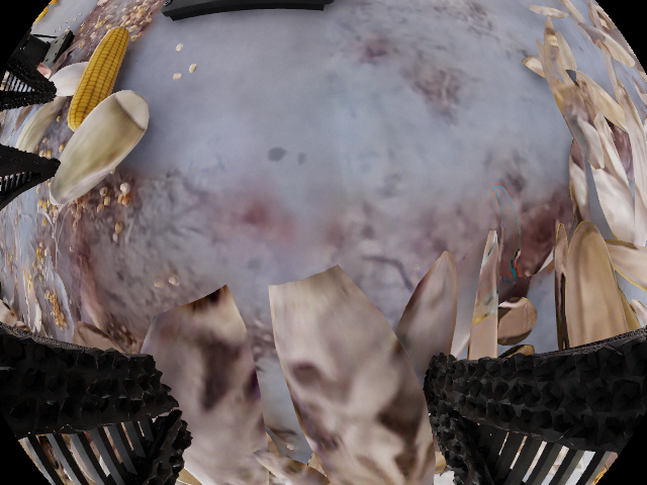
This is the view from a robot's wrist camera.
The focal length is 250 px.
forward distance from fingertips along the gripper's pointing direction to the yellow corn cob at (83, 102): 71 millimetres.
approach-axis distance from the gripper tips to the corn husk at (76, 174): 72 millimetres.
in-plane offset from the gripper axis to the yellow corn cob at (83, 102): Left 245 millimetres / up 190 millimetres.
